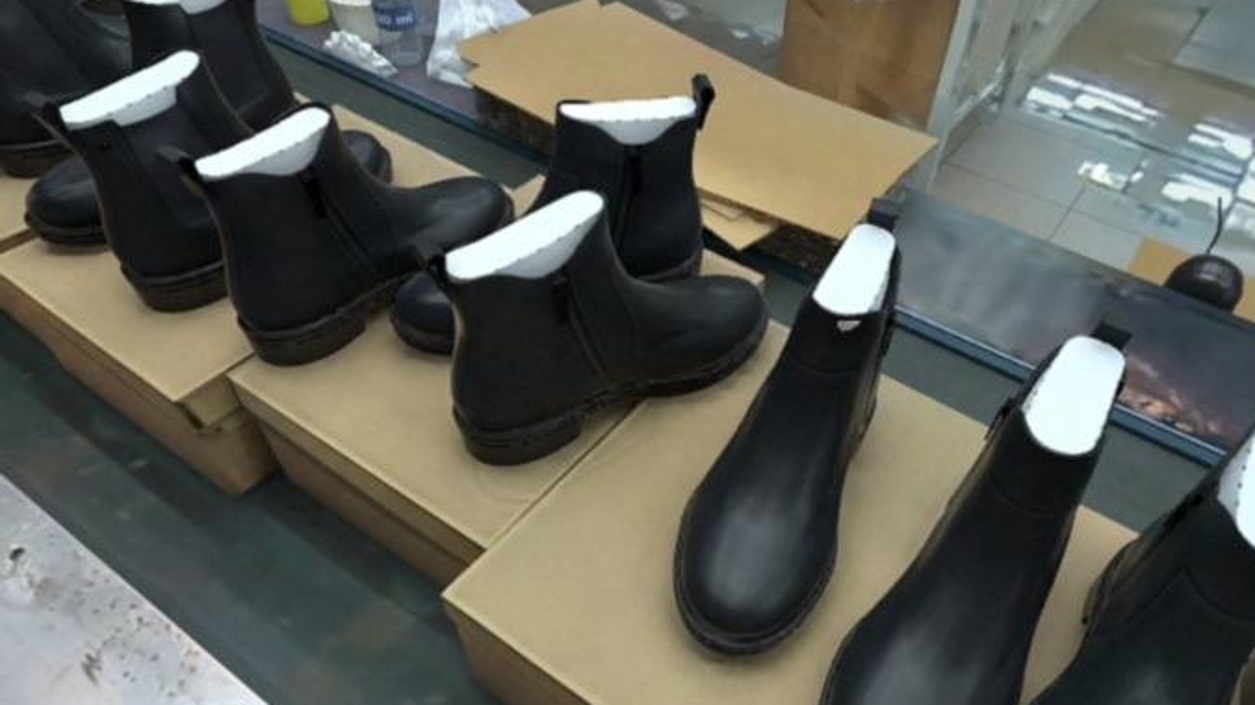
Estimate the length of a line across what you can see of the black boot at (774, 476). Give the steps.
Actual span ≈ 25.1 cm
Edge pixels: (728, 656), (833, 248)
Span in pixels = √((833 - 728)² + (656 - 248)²) = 421 px
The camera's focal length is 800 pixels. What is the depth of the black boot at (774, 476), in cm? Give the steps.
Depth = focal length · actual span / span in pixels = 800 · 25.1 / 421 = 47.7 cm
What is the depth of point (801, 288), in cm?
89.3
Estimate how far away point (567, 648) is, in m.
0.461
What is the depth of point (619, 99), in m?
0.972
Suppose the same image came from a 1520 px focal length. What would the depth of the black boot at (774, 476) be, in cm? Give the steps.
Depth = focal length · actual span / span in pixels = 1520 · 25.1 / 421 = 90.6 cm
